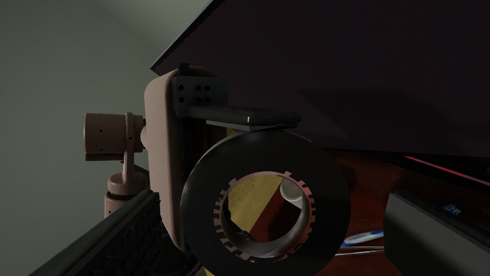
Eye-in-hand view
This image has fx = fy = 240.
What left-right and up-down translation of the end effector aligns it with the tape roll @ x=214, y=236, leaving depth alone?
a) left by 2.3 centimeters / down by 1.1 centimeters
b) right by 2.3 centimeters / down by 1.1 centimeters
a

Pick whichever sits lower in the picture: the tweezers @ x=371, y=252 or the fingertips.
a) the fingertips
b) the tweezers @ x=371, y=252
b

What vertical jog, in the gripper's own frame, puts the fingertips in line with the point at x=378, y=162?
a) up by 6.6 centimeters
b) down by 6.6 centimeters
b

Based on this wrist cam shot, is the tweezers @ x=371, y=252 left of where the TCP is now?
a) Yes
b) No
b

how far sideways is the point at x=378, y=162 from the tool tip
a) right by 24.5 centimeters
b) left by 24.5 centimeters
a

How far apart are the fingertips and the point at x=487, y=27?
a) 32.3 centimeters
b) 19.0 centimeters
b

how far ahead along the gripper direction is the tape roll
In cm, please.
1.0 centimeters

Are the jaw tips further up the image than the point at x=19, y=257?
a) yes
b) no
a

